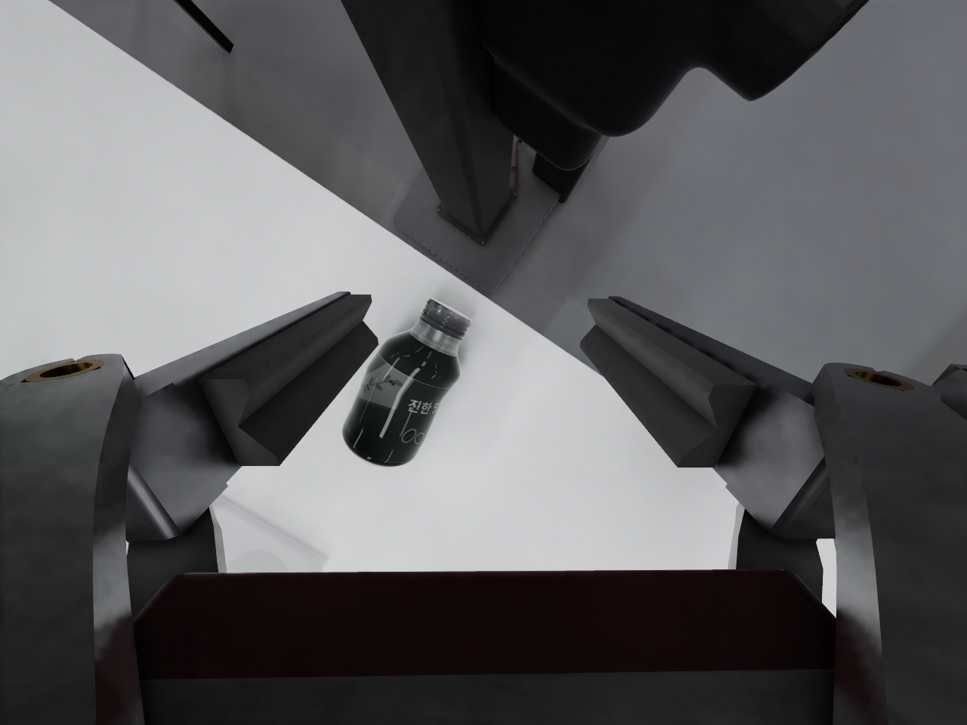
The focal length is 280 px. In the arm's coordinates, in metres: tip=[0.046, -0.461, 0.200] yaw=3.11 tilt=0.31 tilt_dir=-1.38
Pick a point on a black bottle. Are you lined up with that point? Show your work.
Black bottle: pixel (396, 429)
Where the gripper would land: (489, 314)
Error right in the image ~ -0.064 m
Error up in the image ~ -0.083 m
Image right, in the arm's axes = (cos(yaw), sin(yaw)) = (cos(3.11), sin(3.11)) = (-1.000, 0.032)
Image up, in the arm's axes = (-sin(yaw), cos(yaw)) = (-0.032, -1.000)
Move = error right * image right + error up * image up = -0.064 * (-1.000, 0.032) + (-0.083) * (-0.032, -1.000) = (0.067, 0.081) m
New position = tip + move = (0.046, -0.461) + (0.067, 0.081) = (0.113, -0.380) m
Distance to move = sqrt(0.067**2 + 0.081**2) = 0.105 m
Lined up (within 0.02 m)? 0.105 >= 0.02, so no
